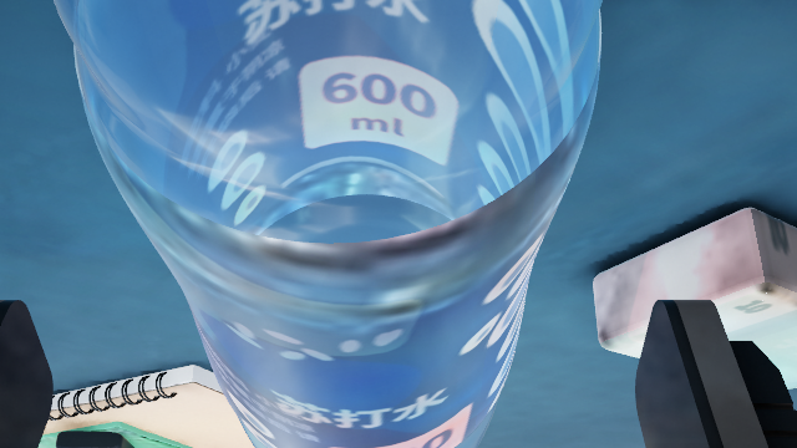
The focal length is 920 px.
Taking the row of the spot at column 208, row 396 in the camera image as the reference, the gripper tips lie above it.
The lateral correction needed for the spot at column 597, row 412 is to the right.
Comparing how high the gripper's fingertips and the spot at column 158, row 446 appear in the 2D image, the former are higher.
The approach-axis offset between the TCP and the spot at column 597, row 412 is 6.0 inches.
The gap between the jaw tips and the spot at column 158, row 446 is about 11.7 inches.
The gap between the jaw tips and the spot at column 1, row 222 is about 5.6 inches.
